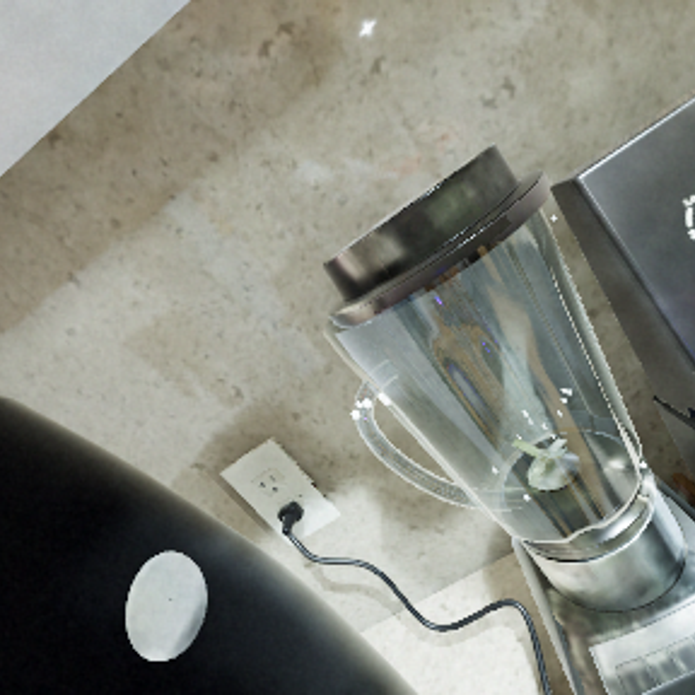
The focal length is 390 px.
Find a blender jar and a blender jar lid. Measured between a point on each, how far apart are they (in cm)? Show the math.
Blender jar: at (517, 372), depth ≈ 18.8 cm
Blender jar lid: at (469, 199), depth ≈ 17.9 cm
Gap in the image plane ≈ 8.4 cm
Depth gap = 18.8 - 17.9 = 0.9 cm
Straight-line distance = √(gap in the image plane² + depth gap²) = √(8.4² + 0.9²) = 8.4 cm
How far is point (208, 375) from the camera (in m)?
0.37
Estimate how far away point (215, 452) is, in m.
0.40
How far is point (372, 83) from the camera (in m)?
0.30
